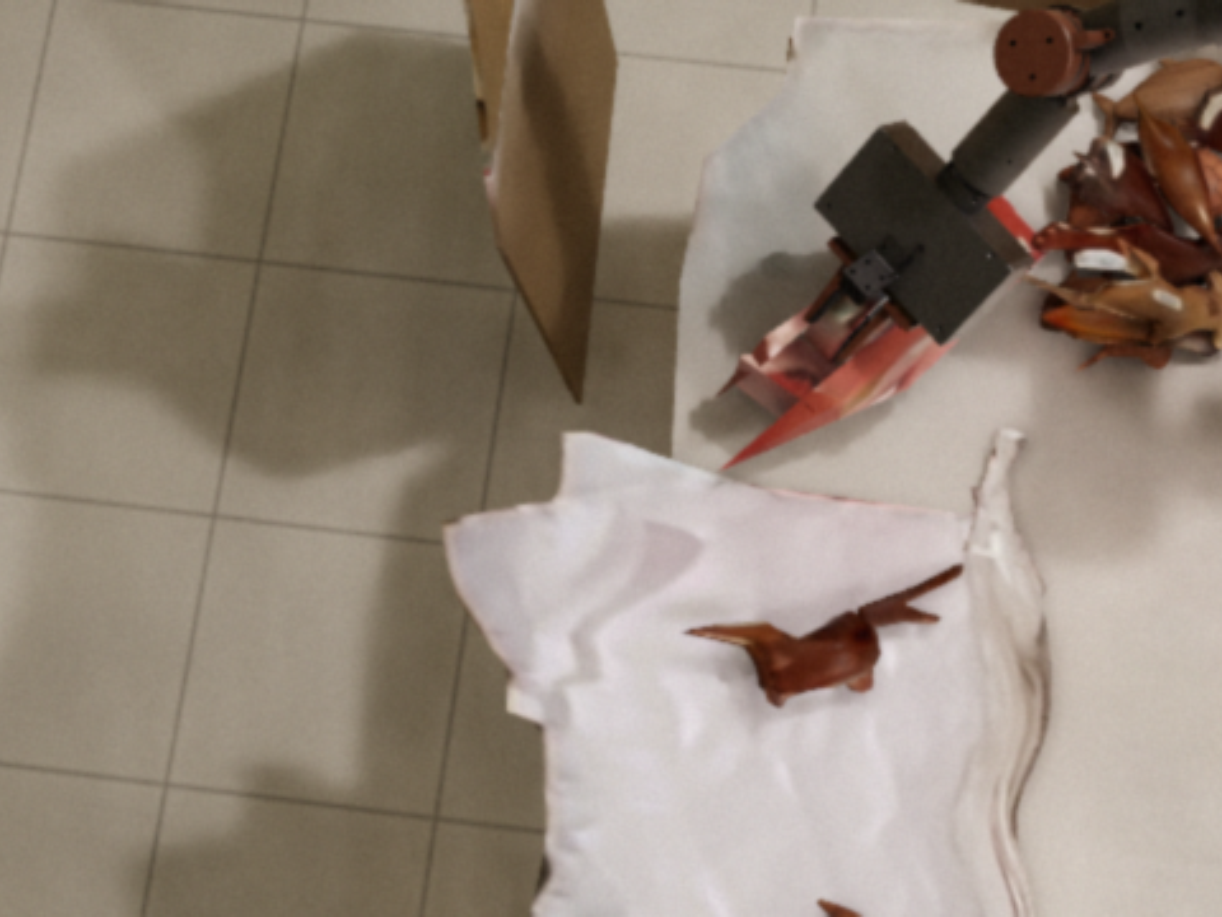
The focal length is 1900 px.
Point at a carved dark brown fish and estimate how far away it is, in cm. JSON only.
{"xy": [1106, 189], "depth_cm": 153.4}
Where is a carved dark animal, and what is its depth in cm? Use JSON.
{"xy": [1220, 123], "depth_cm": 155.4}
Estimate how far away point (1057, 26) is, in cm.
121.2
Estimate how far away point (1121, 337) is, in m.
1.53
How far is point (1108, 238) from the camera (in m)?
1.54
